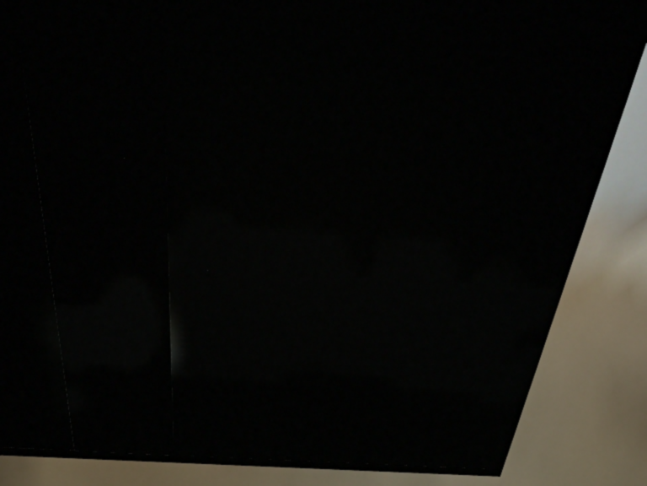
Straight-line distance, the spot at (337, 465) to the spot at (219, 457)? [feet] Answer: 1.8
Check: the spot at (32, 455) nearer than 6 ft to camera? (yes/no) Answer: No
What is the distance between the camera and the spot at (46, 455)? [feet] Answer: 10.1
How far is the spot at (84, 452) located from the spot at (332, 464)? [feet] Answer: 3.7
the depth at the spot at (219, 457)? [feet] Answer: 10.2
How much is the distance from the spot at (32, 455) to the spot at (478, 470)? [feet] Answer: 6.7
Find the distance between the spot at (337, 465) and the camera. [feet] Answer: 10.3
